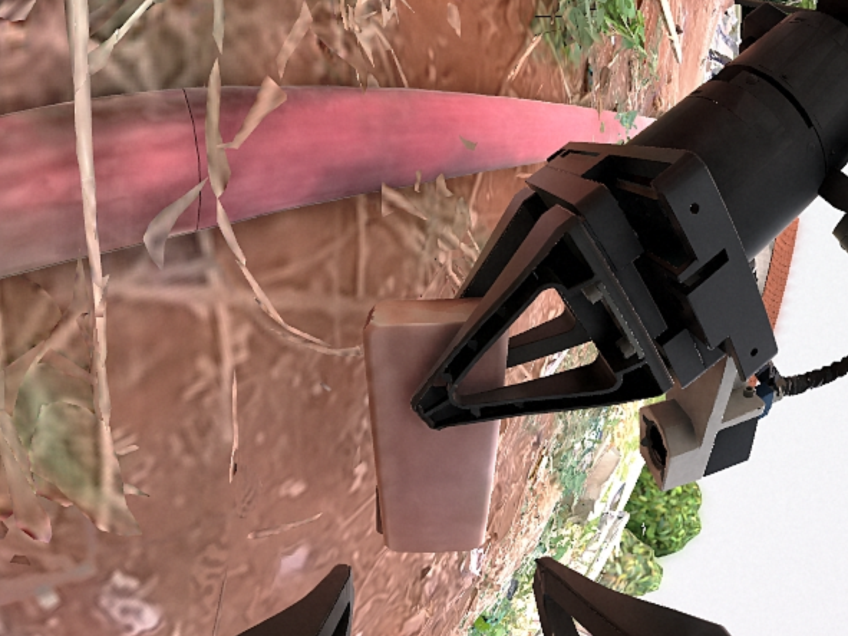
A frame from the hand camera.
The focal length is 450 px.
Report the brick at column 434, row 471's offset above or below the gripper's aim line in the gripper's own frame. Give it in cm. 3 centimetres up
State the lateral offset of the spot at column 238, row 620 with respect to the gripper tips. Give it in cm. 9 centimetres left
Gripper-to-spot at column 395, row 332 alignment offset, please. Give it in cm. 2 centimetres left, 8 centimetres up
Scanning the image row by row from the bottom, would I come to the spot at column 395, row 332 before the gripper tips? no
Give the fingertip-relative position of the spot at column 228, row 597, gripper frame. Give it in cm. 9 centimetres left, 5 centimetres down, 3 centimetres forward
